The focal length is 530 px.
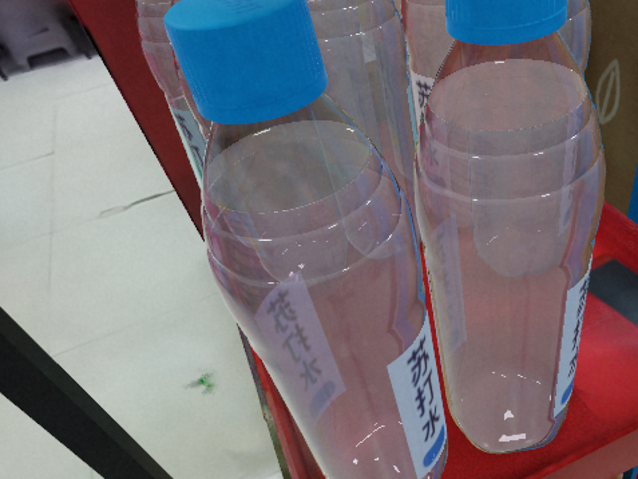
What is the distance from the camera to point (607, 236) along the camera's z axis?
0.33 metres

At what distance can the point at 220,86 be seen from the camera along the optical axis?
126mm

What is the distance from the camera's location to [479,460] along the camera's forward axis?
233 millimetres

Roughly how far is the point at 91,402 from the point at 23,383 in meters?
0.10

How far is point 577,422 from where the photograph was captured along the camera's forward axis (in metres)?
0.23

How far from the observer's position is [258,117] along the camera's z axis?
12.8 centimetres

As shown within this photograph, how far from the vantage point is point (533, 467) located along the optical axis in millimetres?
222

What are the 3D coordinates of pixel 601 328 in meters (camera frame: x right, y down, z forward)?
(0.161, 0.051, 0.274)

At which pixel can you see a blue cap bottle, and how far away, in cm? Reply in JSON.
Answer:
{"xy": [508, 359], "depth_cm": 18.2}

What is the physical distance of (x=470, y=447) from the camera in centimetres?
24.0

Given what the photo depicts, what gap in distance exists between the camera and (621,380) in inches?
9.62

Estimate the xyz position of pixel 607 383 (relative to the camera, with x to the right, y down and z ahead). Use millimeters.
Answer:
(151, 75, 245)
